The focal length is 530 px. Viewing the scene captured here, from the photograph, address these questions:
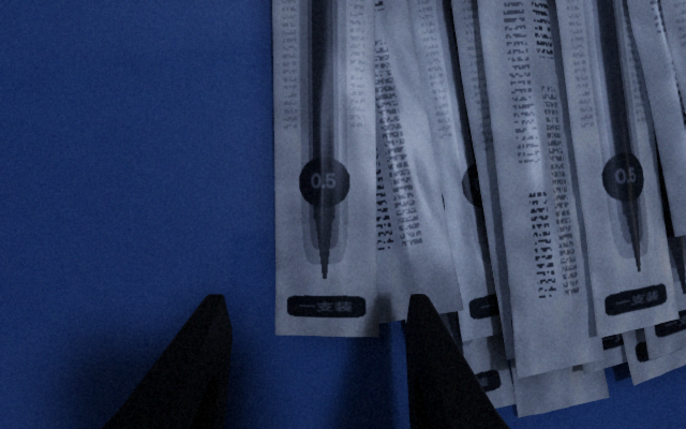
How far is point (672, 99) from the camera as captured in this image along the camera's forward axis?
5.11 inches

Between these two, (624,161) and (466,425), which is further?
(624,161)

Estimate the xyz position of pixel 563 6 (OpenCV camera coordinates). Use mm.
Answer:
(52, -49, 126)

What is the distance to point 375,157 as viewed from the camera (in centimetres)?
12.7

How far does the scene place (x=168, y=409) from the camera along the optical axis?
2.95 inches

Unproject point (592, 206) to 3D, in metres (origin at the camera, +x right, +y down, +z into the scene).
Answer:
(0.059, -0.002, 0.127)

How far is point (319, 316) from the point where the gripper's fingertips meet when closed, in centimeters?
2.0

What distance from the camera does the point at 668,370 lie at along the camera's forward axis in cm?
13.8

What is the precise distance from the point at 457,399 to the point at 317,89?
78 mm

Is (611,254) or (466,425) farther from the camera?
(611,254)

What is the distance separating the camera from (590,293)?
0.129 meters

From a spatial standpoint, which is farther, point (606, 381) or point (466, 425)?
point (606, 381)

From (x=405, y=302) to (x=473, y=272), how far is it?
1.9cm

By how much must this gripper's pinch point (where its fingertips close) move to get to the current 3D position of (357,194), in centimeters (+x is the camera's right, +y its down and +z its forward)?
(0.9, -2.5, 1.7)

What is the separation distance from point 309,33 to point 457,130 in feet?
0.141

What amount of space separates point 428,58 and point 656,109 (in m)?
0.057

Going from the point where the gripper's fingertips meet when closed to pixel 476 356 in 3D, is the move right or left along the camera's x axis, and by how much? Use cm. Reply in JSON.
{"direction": "right", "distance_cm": 3.9}

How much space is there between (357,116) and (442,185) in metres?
0.027

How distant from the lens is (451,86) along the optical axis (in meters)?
0.132

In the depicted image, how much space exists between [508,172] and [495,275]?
25 millimetres

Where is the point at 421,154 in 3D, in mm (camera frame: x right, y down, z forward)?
(19, -14, 127)

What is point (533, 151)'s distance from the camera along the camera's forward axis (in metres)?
0.125

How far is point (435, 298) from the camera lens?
0.128m

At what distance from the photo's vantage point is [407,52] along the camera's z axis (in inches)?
5.01

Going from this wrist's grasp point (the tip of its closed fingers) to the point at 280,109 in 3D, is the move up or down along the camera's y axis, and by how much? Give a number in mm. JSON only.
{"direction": "up", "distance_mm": 45}
